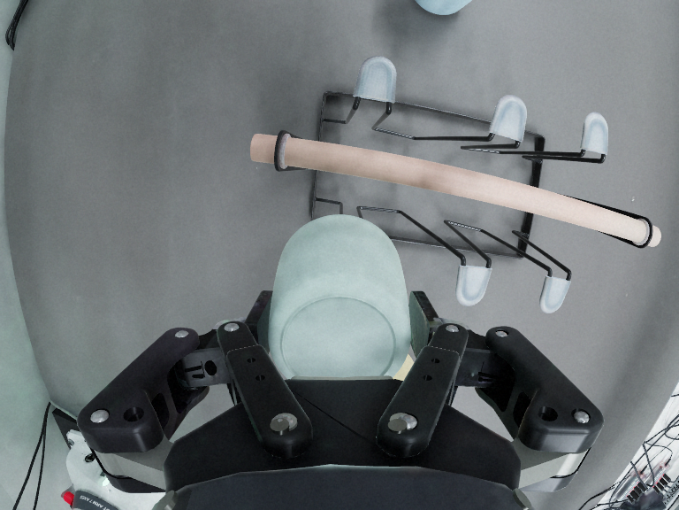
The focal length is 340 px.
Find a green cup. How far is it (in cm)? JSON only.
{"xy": [349, 310], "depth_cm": 12.3}
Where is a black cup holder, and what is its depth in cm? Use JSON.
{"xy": [315, 156], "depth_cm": 15.0}
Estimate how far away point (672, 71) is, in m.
0.257
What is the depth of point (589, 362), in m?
0.375
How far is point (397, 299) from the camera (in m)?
0.127
